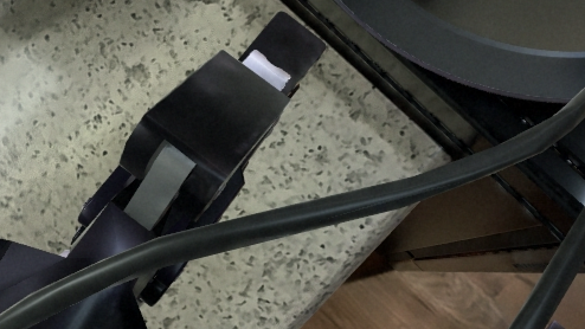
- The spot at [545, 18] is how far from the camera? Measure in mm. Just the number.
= 387
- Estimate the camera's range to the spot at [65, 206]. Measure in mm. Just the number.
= 449
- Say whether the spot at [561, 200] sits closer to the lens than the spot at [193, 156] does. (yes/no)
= No.
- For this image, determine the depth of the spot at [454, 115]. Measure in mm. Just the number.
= 404
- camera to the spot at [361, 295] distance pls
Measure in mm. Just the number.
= 1298
